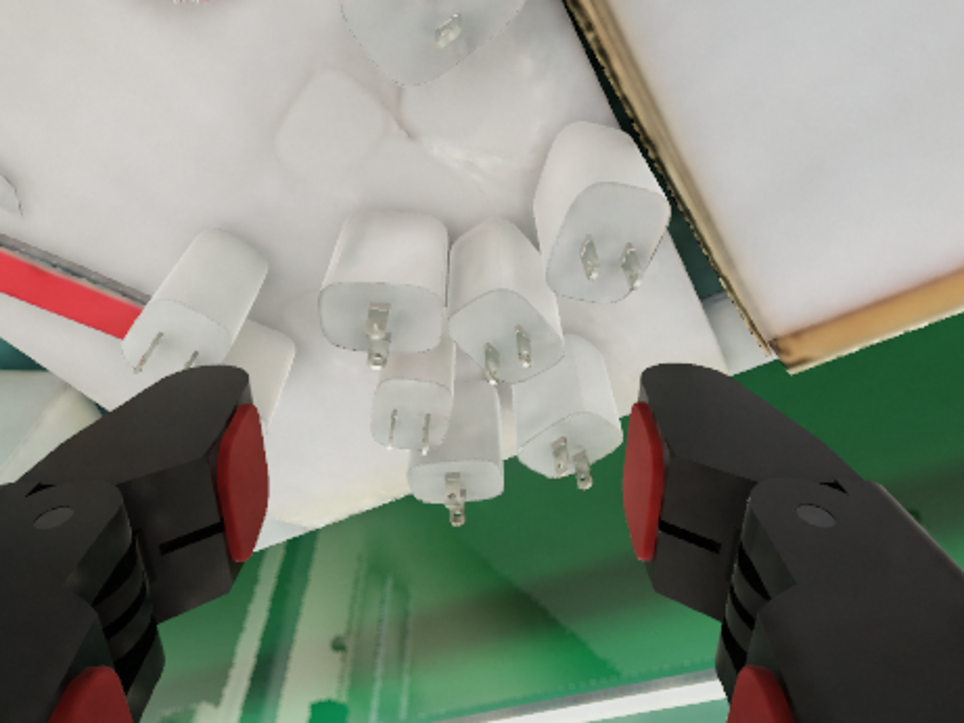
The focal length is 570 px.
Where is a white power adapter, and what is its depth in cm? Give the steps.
Location: (373, 268)
Edge pixels: (322, 286), (445, 294)
Size in the image = sqrt((445 - 322)**2 + (294 - 286)**2) = 123 px
Real size ~ 3.9 cm
Distance = focal length * real size / size in the image = 570 * 3.9 / 123 = 18.1 cm
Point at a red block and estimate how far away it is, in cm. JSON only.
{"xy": [7, 258], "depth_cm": 22.1}
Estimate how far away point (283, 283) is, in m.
0.23
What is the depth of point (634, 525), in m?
0.14
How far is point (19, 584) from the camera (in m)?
0.09
